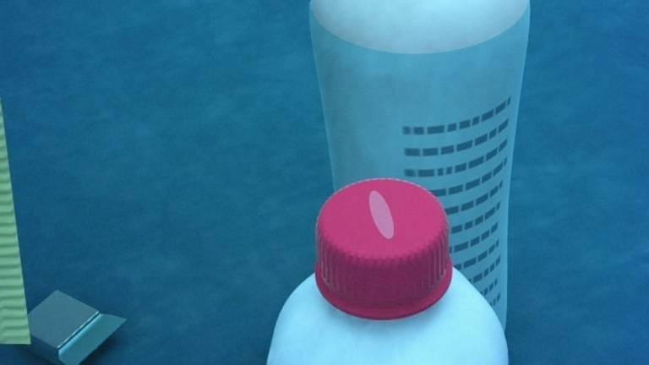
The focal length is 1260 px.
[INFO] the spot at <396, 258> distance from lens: 28.2 cm.
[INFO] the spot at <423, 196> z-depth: 29.7 cm.
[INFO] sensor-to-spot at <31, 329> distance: 46.8 cm.
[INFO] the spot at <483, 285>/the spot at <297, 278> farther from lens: The spot at <297, 278>.
